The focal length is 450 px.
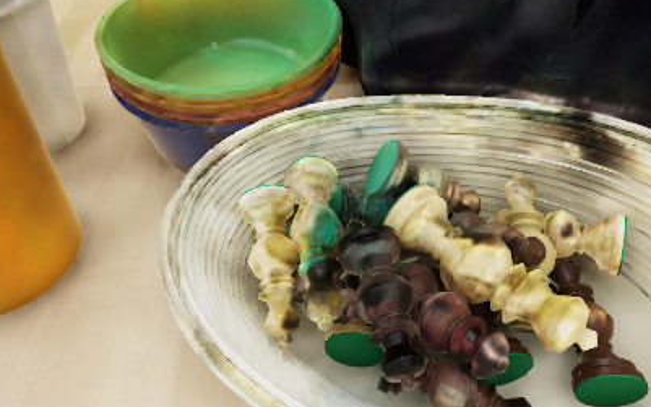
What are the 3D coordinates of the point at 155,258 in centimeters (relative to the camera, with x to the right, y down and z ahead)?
(-8.1, 2.6, 21.7)

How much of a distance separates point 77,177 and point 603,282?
0.892 ft

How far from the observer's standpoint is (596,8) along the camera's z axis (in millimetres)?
200

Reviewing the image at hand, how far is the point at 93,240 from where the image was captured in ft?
0.733

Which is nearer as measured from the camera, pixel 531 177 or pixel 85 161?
pixel 531 177

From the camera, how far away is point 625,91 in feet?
0.654

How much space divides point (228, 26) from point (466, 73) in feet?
0.518

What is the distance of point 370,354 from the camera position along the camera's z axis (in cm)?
17.5

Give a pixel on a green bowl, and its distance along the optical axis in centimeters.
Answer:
(181, 39), 27.8 centimeters

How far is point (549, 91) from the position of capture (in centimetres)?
20.8

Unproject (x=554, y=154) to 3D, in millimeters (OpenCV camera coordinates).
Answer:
(108, -23, 213)

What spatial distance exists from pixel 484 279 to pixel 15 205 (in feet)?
0.575

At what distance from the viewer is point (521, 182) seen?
0.203 meters

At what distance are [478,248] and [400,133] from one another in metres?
0.075

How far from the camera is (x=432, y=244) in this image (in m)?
0.184

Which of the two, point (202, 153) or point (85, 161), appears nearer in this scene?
point (202, 153)

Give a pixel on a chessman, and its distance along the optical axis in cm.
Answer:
(450, 334), 16.3 cm

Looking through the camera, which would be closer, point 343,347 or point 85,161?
point 343,347

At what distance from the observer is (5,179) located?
0.528ft
